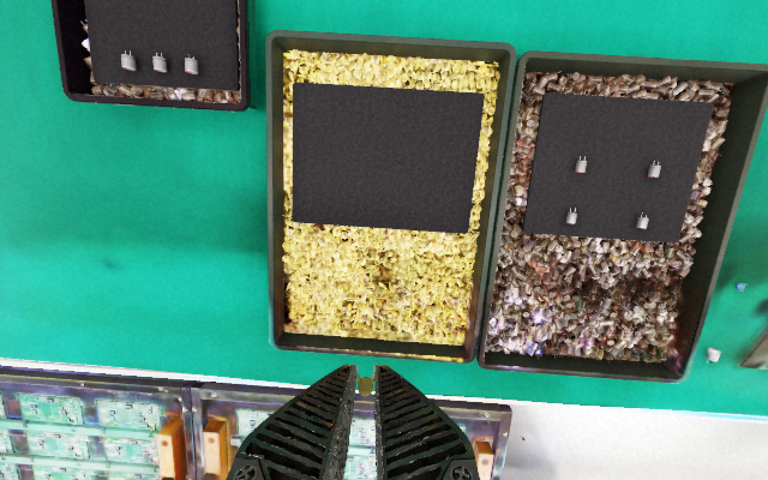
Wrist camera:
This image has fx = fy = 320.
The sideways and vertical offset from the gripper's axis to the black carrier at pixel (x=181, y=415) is 20.7 centimetres to the left and 18.8 centimetres down.
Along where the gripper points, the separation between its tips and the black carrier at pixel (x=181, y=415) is 15.0 centimetres.
